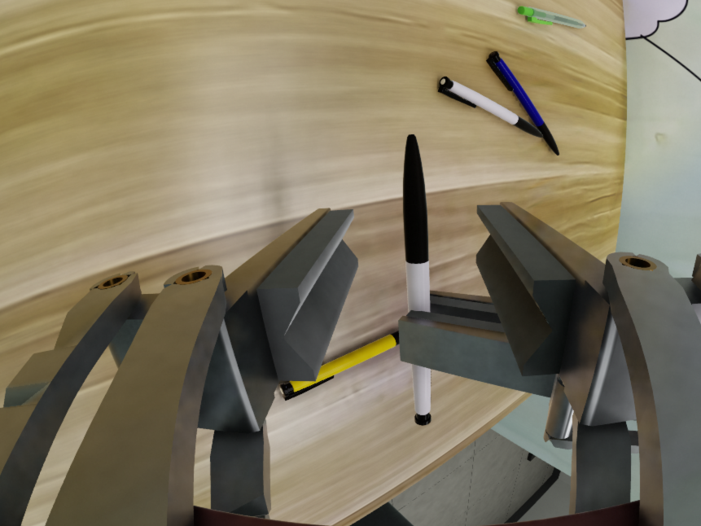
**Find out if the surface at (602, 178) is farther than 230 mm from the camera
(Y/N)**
Y

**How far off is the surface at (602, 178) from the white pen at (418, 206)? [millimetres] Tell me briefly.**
Close to 437 mm.

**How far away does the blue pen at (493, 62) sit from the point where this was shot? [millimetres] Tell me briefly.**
Around 265 mm.

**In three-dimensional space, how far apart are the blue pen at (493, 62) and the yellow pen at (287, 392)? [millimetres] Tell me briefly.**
About 293 mm apart.

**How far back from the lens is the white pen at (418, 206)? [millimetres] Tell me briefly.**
Maybe 144 mm.

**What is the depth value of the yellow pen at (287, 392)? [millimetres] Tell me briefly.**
It's about 230 mm away.

